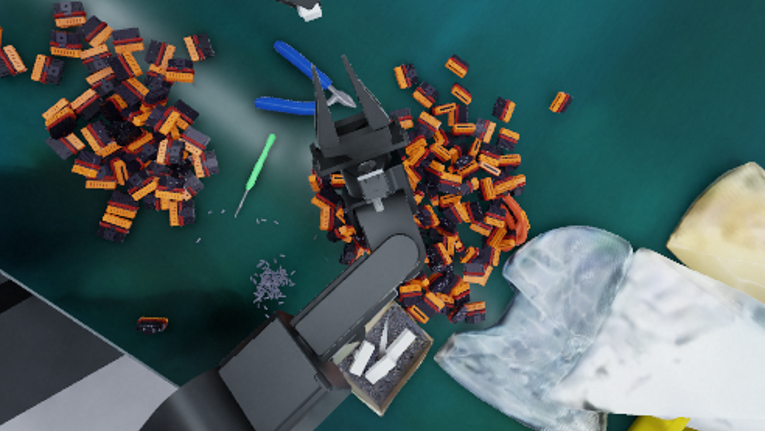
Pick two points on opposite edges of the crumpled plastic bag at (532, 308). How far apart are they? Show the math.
Real size: about 32.1 cm
Edges: (516, 420), (544, 231)
Apparent size = sqrt((544 - 516)^2 + (420 - 231)^2) = 191 px
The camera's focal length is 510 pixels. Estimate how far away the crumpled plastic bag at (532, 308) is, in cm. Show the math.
Depth = focal length * real size / apparent size = 510 * 32.1 / 191 = 85.7 cm
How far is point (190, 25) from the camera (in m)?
0.728
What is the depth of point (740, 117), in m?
1.019
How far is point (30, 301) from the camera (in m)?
1.174
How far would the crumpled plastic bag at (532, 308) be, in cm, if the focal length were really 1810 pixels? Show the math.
Depth = focal length * real size / apparent size = 1810 * 32.1 / 191 = 304.2 cm
